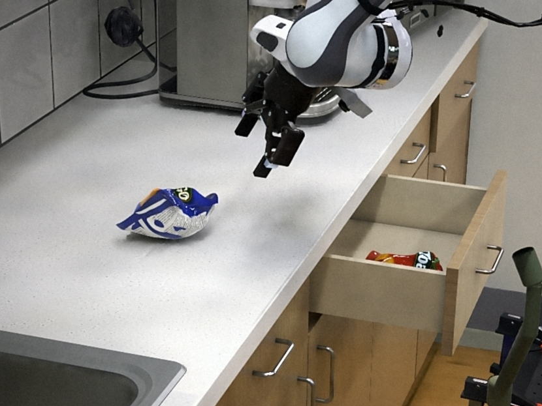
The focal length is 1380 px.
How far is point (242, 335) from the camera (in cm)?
180.3
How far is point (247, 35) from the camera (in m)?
2.488
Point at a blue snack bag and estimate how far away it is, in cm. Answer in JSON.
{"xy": [160, 205], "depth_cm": 200.2}
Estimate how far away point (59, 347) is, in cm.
175.3
